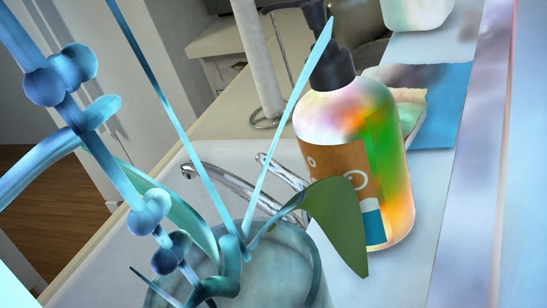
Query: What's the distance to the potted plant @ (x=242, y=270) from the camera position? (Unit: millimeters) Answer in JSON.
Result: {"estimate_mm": 225}
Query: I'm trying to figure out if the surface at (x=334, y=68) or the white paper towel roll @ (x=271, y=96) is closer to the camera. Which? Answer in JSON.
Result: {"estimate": "surface at (x=334, y=68)"}
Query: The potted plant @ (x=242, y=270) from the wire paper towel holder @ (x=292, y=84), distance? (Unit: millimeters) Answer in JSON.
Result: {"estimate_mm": 903}
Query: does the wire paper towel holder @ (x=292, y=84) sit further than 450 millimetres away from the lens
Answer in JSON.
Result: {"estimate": true}
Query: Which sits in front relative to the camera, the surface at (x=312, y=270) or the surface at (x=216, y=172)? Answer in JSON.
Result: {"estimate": "surface at (x=312, y=270)"}
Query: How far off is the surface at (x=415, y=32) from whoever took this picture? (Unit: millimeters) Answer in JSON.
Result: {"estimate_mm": 614}
